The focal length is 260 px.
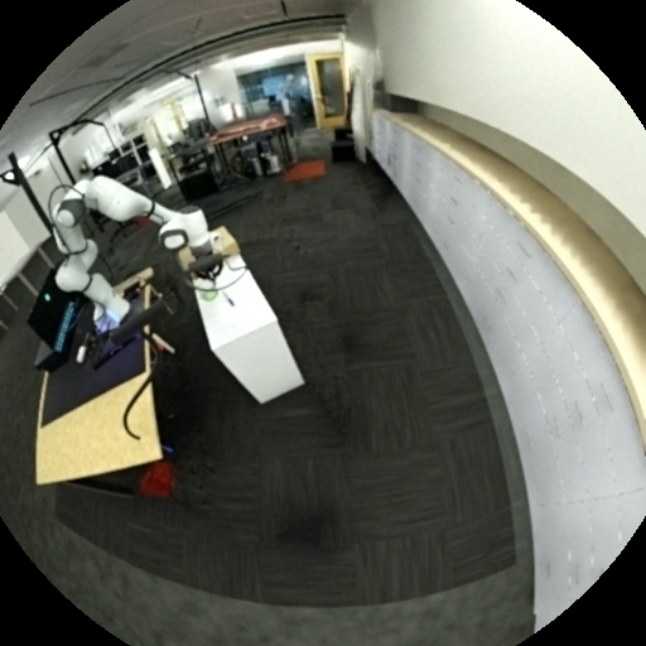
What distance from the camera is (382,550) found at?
36.56 inches

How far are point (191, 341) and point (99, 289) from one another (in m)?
1.103

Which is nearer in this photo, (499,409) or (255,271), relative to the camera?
(499,409)

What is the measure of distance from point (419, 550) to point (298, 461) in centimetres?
84.0

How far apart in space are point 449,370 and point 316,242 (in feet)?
5.430

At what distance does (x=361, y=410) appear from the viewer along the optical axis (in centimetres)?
142.1

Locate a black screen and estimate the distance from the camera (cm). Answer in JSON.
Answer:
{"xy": [51, 303], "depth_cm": 92.5}

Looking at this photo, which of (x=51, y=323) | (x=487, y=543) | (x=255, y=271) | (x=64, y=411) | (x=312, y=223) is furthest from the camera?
(x=312, y=223)

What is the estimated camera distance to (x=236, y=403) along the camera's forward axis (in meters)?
1.530

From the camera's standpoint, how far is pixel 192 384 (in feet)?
5.384

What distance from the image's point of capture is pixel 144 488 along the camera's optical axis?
1142 mm

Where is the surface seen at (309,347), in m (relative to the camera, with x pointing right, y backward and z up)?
(-0.088, -1.718, -0.164)

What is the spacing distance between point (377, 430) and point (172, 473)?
4.193 feet

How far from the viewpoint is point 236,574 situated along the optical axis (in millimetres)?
878

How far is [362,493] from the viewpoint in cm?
113.7

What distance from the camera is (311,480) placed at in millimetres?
1213

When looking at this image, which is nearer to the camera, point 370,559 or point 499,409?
point 370,559

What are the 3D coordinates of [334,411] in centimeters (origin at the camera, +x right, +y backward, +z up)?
(6.9, -143.6, -51.3)
